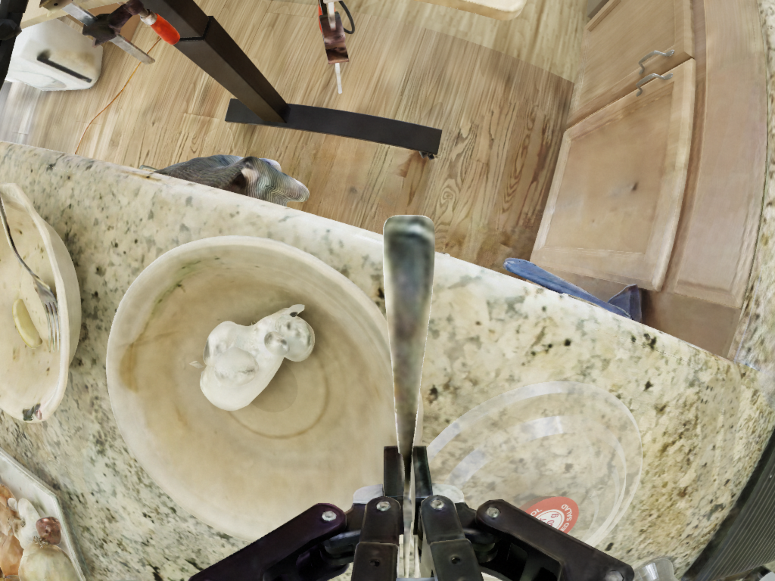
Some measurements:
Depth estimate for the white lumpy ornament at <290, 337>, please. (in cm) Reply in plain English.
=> Seen from the camera, the white lumpy ornament at <290, 337> lies at a depth of 21.6 cm.
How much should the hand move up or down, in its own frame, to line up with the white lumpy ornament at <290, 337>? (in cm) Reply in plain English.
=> In the gripper's own frame, the vertical correction needed to align with the white lumpy ornament at <290, 337> is 4.1 cm up.
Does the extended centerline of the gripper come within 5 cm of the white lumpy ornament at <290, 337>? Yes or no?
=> No
